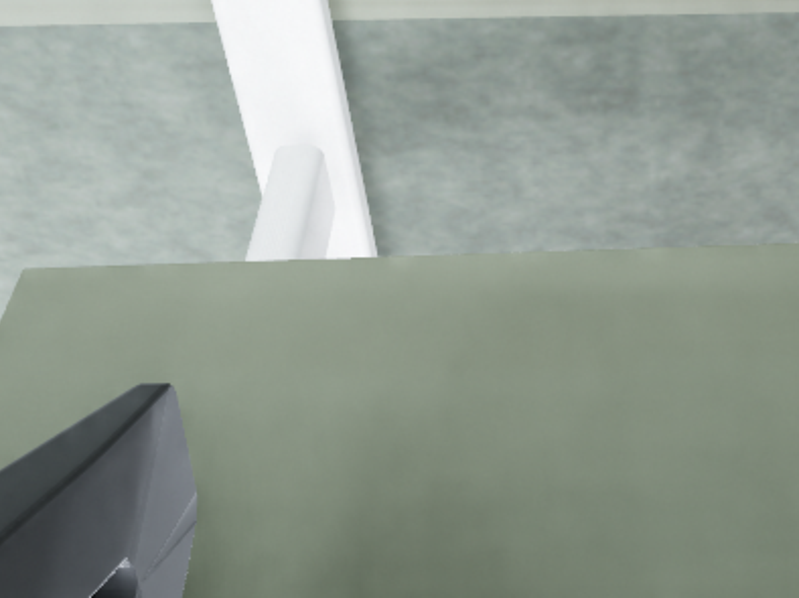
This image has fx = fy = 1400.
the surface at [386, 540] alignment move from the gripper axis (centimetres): 2.5 to the left, 2.7 down
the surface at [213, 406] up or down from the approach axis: down
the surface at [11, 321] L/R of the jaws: left
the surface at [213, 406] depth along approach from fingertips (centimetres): 3.4
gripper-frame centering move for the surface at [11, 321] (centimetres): 7.5 to the left, 2.3 down
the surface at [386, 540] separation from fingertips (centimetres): 4.0
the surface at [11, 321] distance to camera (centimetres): 17.1
